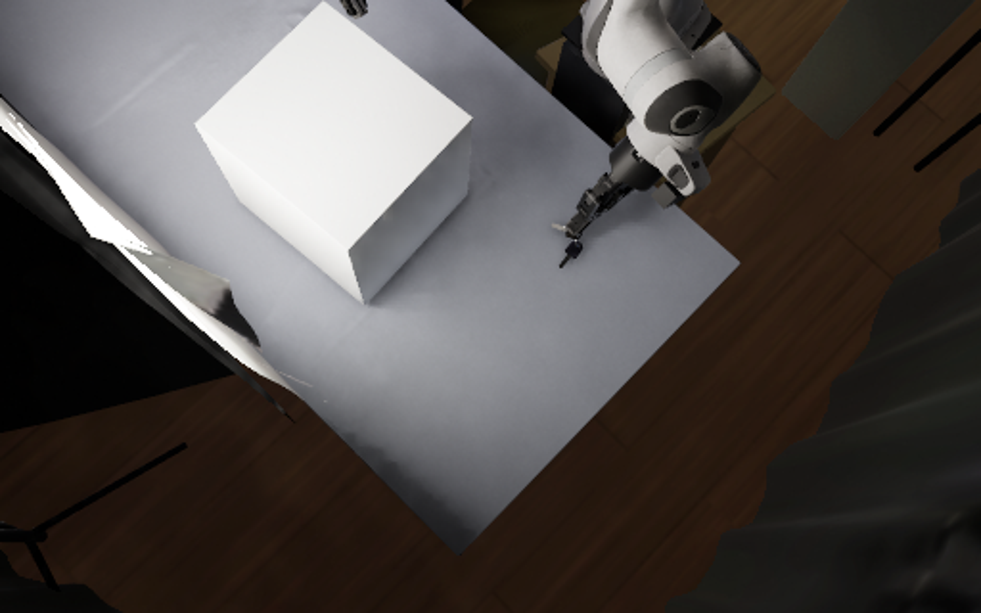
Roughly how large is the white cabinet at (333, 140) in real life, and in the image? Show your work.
Physical size ≈ 32.8 cm
Endpoints: (250, 70), (436, 226)
Size in pixels = √((436 − 250)² + (226 − 70)²) = 243 px
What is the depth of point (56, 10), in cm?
137.7
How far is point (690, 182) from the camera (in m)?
1.144
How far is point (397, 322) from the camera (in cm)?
127.5
